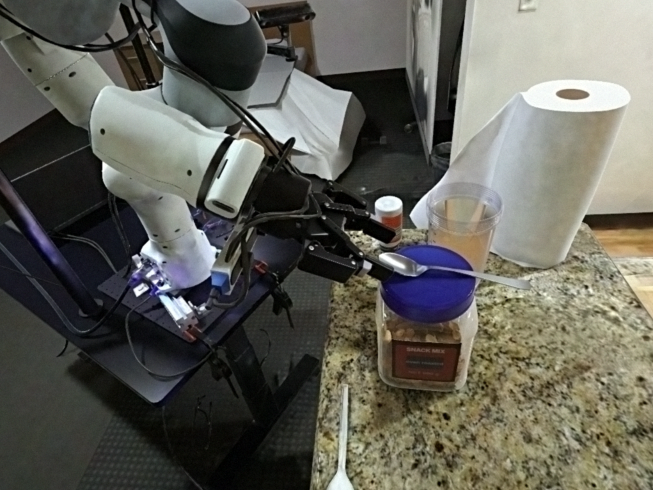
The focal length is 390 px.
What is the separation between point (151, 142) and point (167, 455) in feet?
4.881

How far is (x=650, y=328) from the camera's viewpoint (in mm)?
573

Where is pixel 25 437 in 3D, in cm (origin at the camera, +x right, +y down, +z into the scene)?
(-123.9, 79.2, 159.6)

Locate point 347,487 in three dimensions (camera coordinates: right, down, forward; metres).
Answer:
(0.025, 0.281, 0.450)

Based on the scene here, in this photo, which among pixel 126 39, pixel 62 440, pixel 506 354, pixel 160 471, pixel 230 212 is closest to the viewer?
pixel 230 212

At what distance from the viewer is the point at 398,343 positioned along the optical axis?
0.474m

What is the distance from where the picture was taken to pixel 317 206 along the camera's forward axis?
0.419m

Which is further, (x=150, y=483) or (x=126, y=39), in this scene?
(x=150, y=483)

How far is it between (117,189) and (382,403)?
60.4 cm

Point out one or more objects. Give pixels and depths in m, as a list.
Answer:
- metal spoon (409, 269): 0.476 m
- white spoon (337, 480): 0.456 m

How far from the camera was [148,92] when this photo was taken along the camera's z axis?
17.02 inches

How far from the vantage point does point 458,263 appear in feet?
1.562

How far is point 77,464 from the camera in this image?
1.488m

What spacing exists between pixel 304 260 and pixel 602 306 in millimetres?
515

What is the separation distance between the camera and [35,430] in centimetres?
161.5

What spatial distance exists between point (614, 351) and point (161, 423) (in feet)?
5.235

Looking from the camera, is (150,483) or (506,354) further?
(150,483)

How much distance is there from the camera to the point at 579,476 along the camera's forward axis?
0.441 metres
